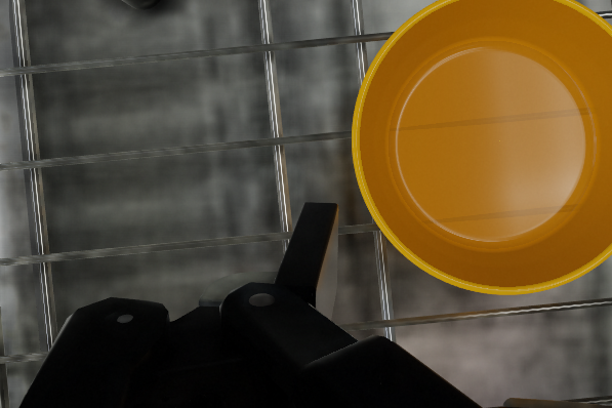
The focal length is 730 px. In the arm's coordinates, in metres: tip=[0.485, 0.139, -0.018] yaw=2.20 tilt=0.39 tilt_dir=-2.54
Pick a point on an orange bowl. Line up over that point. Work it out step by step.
Orange bowl: pixel (540, 170)
Going straight down, the gripper lands at: (503, 218)
Offset right in the image ≈ 0.009 m
Offset up in the image ≈ 0.014 m
Image right, in the arm's axes = (cos(yaw), sin(yaw)) = (cos(2.20), sin(2.20)) = (-0.589, 0.808)
Image up, in the arm's axes = (-sin(yaw), cos(yaw)) = (-0.808, -0.589)
Move = offset right · image right + offset up · image up = 0.009 · (-0.589, 0.808) + 0.014 · (-0.808, -0.589) = (-0.017, -0.001) m
Target = tip + move = (0.485, 0.139) + (-0.017, -0.001) = (0.468, 0.138) m
Distance to move = √((-0.017)² + (-0.001)²) = 0.017 m
Lined up before the move (within 0.02 m)? 0.017 < 0.02, so yes
